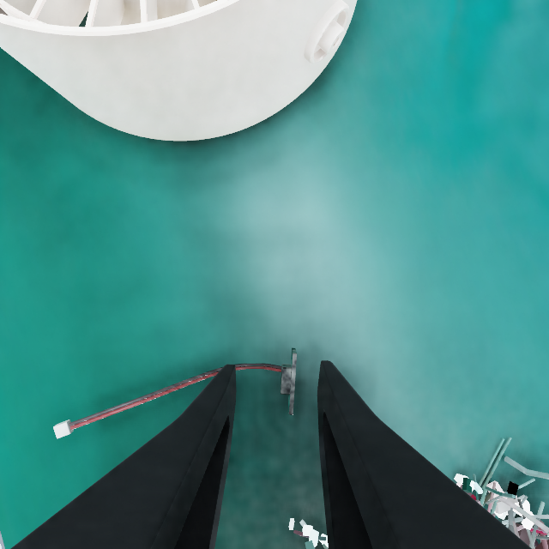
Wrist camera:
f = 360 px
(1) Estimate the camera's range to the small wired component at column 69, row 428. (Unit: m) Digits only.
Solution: 0.113
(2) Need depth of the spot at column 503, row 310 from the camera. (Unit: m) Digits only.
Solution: 0.137
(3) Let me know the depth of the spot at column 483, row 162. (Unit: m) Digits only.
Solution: 0.138
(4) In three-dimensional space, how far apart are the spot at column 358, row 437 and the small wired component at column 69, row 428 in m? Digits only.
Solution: 0.094
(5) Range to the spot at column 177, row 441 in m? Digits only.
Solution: 0.068
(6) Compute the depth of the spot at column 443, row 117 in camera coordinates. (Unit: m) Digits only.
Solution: 0.139
